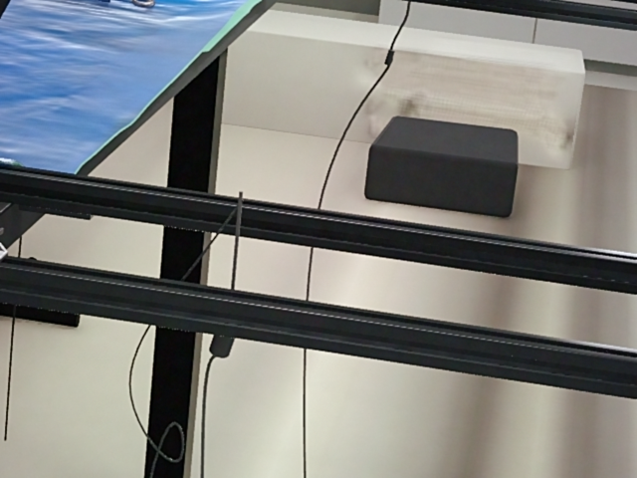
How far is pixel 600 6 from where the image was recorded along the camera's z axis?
189.9 cm

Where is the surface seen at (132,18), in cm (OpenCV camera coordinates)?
(-17.3, -20.5, 168.6)

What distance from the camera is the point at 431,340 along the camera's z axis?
0.929 meters

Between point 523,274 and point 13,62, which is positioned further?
point 13,62

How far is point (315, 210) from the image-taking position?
1.109 m

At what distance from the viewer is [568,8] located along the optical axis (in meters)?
1.892

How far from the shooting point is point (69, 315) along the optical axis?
2.915 m

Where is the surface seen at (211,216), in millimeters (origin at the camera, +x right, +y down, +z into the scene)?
(-66, -14, 1112)

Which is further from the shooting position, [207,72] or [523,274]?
[207,72]

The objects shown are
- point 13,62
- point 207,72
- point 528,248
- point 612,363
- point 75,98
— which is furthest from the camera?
point 207,72

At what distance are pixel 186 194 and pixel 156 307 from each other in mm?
175

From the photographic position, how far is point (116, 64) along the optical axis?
59.23 inches

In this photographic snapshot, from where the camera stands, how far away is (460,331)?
94.2 centimetres

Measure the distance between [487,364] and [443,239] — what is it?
0.171 metres

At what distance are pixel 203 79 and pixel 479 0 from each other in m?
0.353

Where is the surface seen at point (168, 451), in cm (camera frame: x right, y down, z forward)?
(-18.4, 26.1, 222.7)

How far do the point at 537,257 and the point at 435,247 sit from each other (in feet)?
0.204

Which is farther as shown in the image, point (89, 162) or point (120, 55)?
point (120, 55)

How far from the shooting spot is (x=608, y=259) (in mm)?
1076

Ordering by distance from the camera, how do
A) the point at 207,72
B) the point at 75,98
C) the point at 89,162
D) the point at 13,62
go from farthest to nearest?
the point at 207,72 → the point at 13,62 → the point at 75,98 → the point at 89,162

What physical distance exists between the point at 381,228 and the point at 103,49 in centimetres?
53.6

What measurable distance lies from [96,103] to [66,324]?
1.577 metres

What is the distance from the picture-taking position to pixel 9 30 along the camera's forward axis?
1.585m
